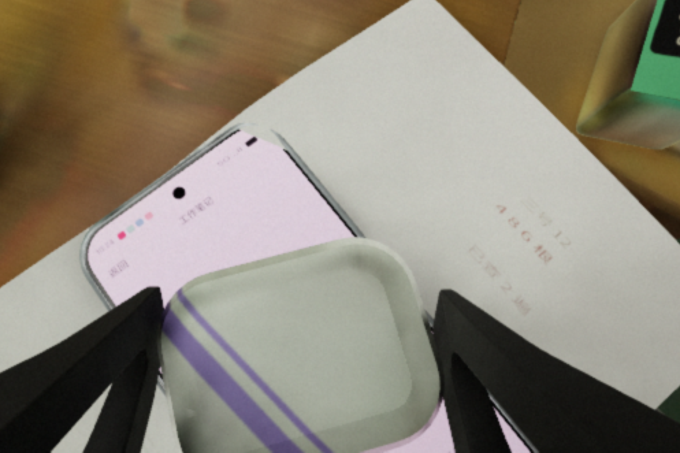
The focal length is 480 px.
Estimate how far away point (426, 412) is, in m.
0.101
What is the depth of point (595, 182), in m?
0.161
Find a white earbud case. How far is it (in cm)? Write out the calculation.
Pixel: (289, 351)
Endpoints: (163, 382), (432, 332)
Apparent span = sqrt((432 - 163)**2 + (382 - 332)**2) = 274 px
Physical span ~ 5.9 cm
Depth = focal length * physical span / apparent span = 480 * 5.9 / 274 = 10.3 cm
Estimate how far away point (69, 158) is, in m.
0.174
